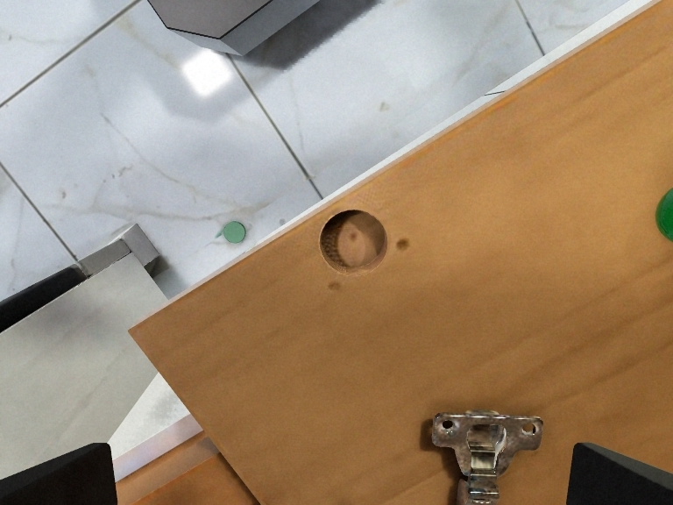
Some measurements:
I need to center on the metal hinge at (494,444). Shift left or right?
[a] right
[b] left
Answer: [a]
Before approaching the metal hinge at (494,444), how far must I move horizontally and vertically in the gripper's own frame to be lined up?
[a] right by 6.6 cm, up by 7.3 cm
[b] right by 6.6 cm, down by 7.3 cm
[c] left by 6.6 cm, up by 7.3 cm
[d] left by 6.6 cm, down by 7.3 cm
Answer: [b]
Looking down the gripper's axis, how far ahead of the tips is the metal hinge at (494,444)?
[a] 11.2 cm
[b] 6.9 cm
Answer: [a]
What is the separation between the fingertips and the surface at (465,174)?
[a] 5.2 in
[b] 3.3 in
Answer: [a]
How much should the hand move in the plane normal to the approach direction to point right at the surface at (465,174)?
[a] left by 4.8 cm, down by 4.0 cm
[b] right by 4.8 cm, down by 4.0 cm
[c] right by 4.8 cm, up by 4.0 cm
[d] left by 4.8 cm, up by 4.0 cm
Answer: [c]
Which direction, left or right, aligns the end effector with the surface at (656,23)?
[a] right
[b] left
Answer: [a]
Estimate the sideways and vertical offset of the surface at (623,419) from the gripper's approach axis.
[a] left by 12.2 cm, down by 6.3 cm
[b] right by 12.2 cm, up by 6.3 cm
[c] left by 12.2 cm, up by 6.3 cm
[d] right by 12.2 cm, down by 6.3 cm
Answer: [d]
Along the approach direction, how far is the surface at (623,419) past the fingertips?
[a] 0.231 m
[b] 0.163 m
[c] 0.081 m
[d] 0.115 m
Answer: [d]
